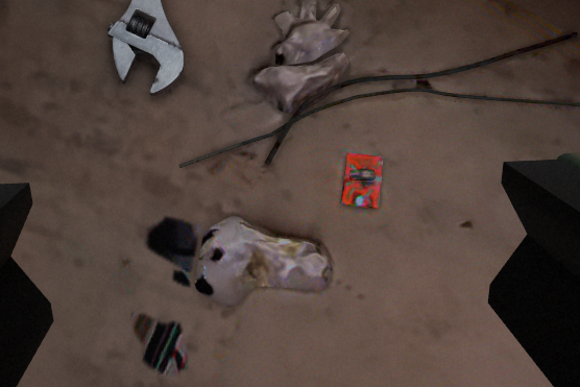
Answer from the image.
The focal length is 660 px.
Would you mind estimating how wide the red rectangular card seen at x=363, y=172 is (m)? Just about 0.049m.
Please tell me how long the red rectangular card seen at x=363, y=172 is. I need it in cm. I'd put the red rectangular card seen at x=363, y=172 at 6.9cm.
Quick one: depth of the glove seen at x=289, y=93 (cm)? 80.8cm or so.
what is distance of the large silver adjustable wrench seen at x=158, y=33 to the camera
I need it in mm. It's about 795mm away.
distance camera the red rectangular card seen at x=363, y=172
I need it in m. The red rectangular card seen at x=363, y=172 sits about 0.826m away.
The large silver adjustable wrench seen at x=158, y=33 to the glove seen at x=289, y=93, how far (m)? They're about 0.175m apart.
